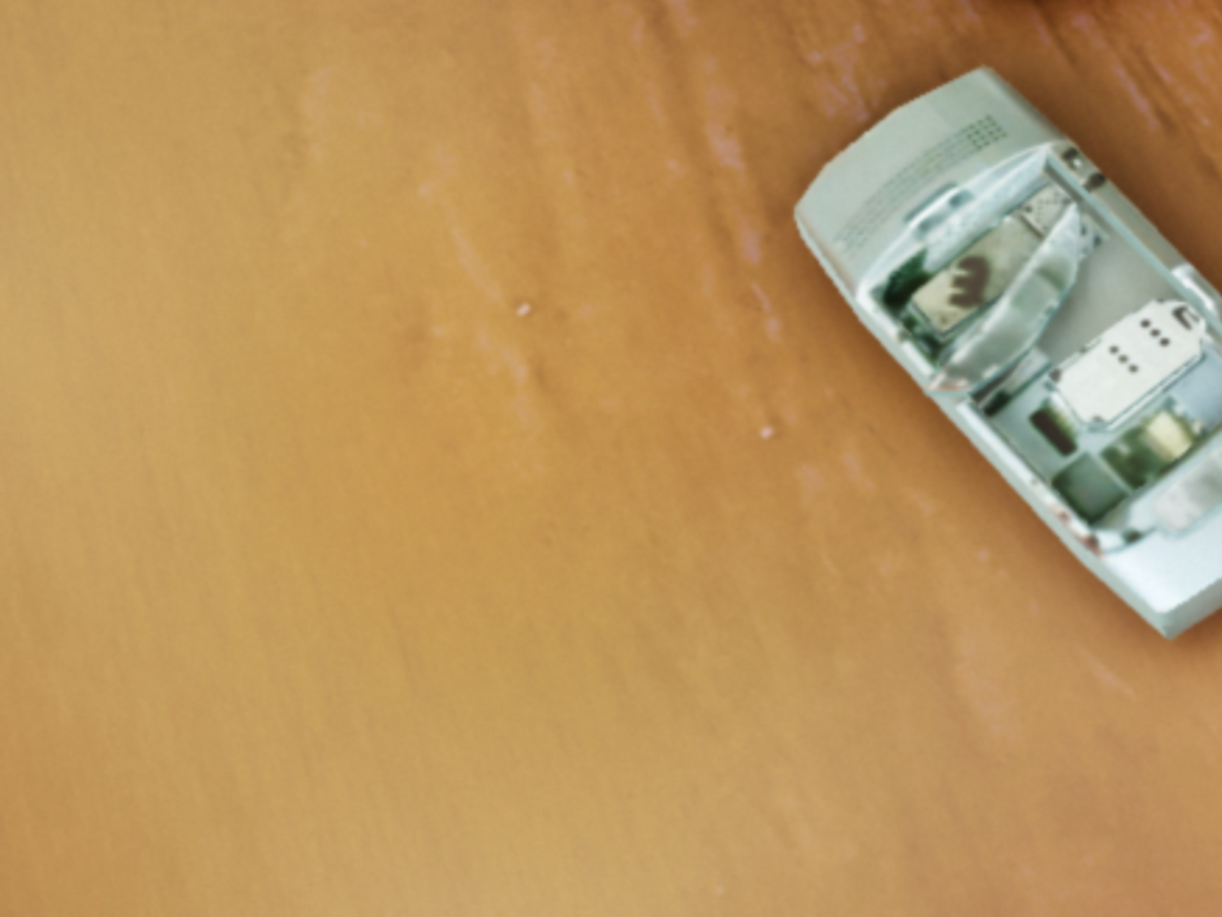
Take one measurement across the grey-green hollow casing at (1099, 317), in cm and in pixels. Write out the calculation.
Real size ≈ 4.9 cm
Endpoints: (970, 440), (1174, 247)
Size in the image = sqrt((1174 - 970)^2 + (440 - 247)^2) = 281 px
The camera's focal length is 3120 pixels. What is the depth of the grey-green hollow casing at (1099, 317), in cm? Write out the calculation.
Depth = focal length * real size / size in the image = 3120 * 4.9 / 281 = 54.4 cm
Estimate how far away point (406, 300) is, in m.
0.58
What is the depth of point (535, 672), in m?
0.54
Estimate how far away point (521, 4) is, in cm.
60.6
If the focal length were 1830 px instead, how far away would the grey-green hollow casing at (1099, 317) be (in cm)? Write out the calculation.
Depth = focal length * real size / size in the image = 1830 * 4.9 / 281 = 31.9 cm
